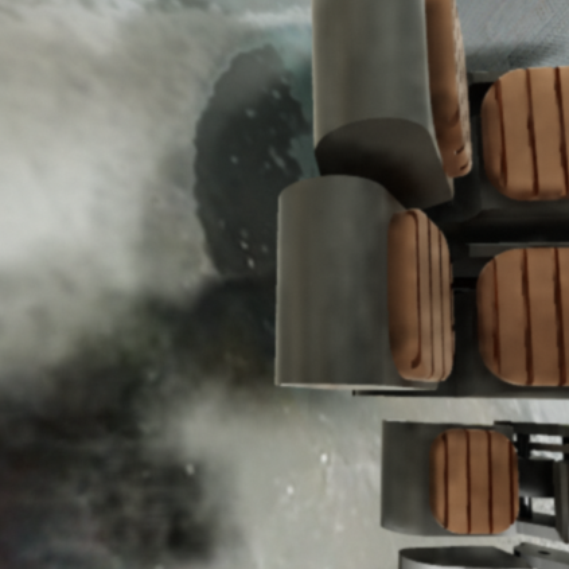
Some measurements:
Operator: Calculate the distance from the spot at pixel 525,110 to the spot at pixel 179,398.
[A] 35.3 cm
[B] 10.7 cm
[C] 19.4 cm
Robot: B
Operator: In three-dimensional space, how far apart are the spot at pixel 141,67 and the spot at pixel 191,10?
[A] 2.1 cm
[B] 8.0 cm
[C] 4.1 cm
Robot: C
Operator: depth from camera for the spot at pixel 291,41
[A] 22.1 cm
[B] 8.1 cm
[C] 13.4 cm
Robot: A
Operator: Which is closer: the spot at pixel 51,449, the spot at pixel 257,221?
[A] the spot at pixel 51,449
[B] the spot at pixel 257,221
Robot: A
